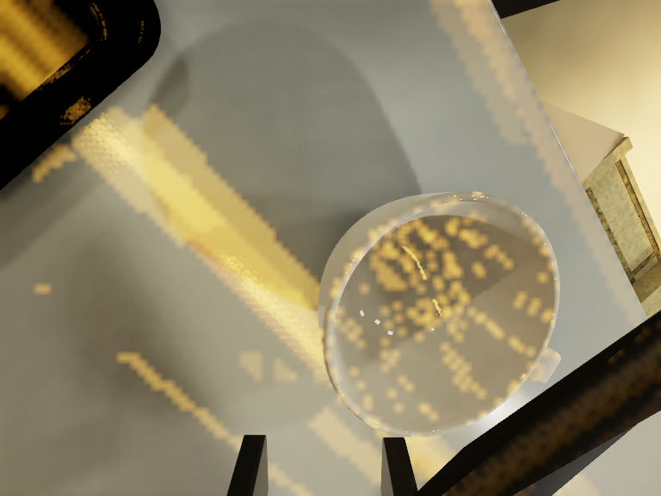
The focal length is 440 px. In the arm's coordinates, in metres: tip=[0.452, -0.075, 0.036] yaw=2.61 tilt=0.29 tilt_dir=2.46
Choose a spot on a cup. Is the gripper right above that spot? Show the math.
Cup: at (396, 310)
Going straight down, the gripper lands at: (273, 328)
Offset right in the picture ~ 0.065 m
Offset up in the picture ~ 0.006 m
Picture right, in the arm's axes = (cos(yaw), sin(yaw)) = (cos(2.61), sin(2.61)) = (-0.862, 0.507)
Picture up, in the arm's axes = (-sin(yaw), cos(yaw)) = (-0.507, -0.862)
Move = offset right * picture right + offset up * picture up = 0.065 * (-0.862, 0.507) + 0.006 * (-0.507, -0.862) = (-0.059, 0.028) m
New position = tip + move = (0.452, -0.075) + (-0.059, 0.028) = (0.393, -0.047) m
Length of the move = sqrt((-0.059)**2 + 0.028**2) = 0.065 m
Lined up (within 0.02 m)? 0.065 >= 0.02, so no
